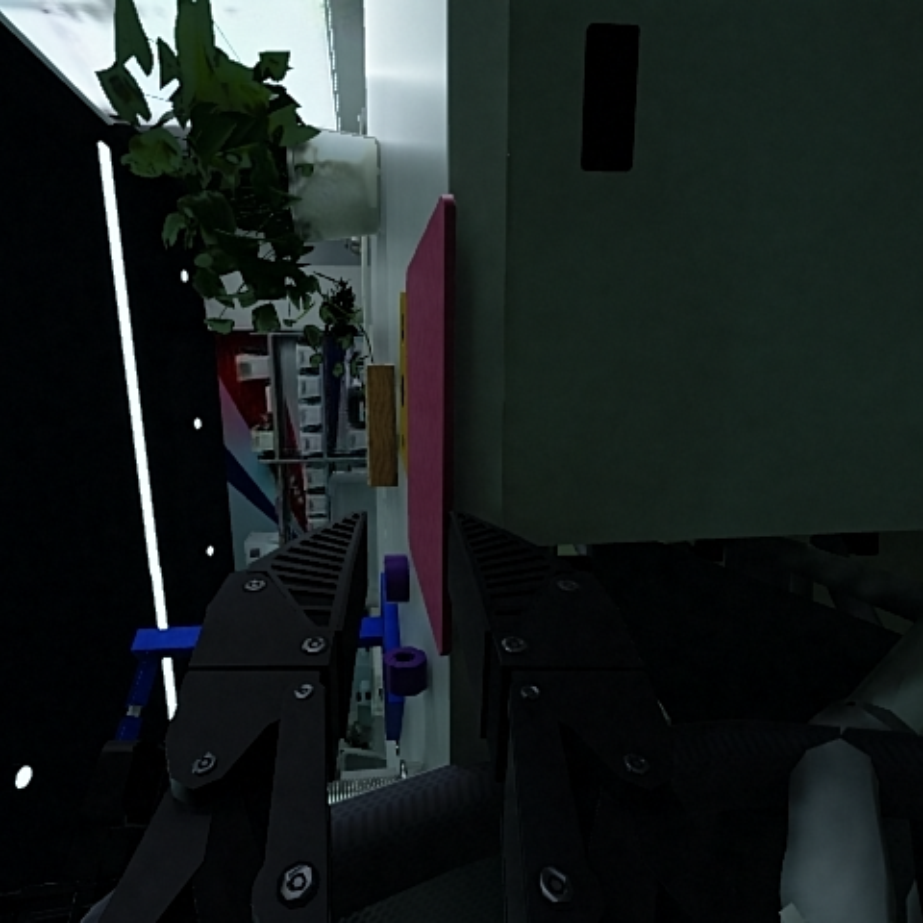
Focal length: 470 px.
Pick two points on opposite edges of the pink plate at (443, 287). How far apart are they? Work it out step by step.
Real size ≈ 16.9 cm
Edge pixels: (430, 215), (430, 628)
Size in the image = 628 - 215 = 413 px
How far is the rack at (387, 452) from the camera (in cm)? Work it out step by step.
Real size ≈ 12.8 cm
Edge pixels: (380, 365), (383, 486)
Size in the image = √((383 - 380)² + (486 - 365)²) = 121 px
Distance = focal length × real size / size in the image = 470 × 12.8 / 121 = 49.7 cm
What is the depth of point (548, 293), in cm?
20.5
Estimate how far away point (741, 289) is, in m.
0.21
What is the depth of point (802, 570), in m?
0.41
